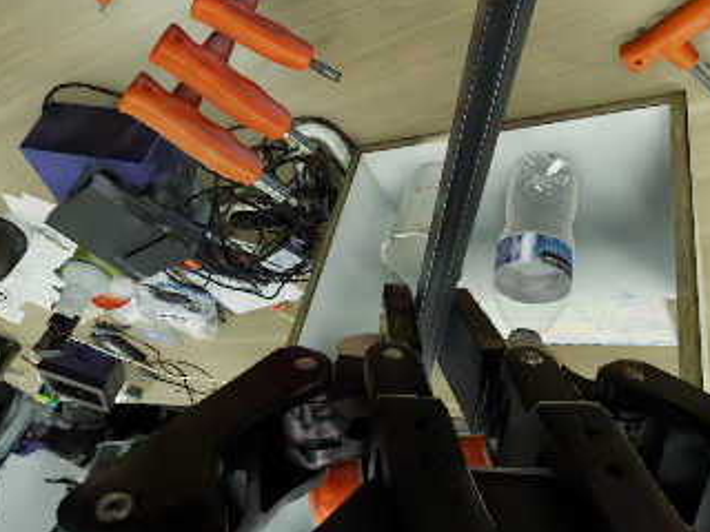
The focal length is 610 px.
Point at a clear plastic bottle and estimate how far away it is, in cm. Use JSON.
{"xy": [540, 211], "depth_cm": 54.2}
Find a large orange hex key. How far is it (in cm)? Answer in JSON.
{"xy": [642, 52], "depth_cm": 46.9}
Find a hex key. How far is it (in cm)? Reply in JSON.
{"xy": [276, 45], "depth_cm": 34.5}
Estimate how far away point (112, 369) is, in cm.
150.7
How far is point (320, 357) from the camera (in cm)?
12.3
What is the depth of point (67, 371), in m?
1.485
